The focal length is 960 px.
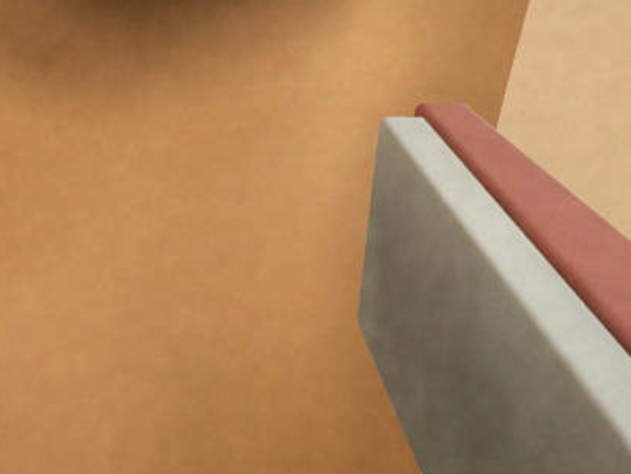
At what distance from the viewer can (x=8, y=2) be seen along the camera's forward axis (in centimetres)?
12.3

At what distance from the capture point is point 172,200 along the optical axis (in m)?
0.133

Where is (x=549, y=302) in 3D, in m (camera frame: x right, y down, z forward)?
(0.011, 0.003, 0.050)

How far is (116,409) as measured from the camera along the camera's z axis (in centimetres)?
13.8

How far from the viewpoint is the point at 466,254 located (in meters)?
0.057

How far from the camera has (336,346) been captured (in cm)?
14.1

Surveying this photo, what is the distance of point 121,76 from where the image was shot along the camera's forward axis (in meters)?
0.127

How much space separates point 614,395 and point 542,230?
0.048ft

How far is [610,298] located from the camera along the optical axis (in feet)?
0.162

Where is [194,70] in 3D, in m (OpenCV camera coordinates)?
(-0.016, -0.023, 0.129)

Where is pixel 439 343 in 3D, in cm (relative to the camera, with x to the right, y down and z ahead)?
(0.7, 0.6, 6.1)

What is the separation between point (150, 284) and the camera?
5.30 inches

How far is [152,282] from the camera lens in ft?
0.442
